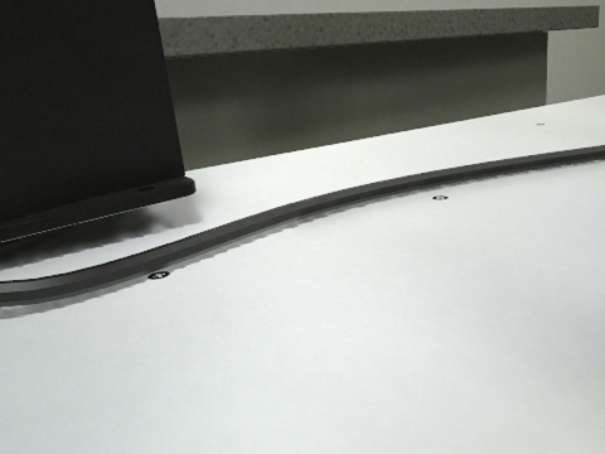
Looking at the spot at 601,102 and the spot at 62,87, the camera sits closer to the spot at 62,87.
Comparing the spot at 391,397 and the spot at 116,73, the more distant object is the spot at 116,73.
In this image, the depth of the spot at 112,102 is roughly 168 mm.
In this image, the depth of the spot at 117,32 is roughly 165 mm.
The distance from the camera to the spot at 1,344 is 111 mm.
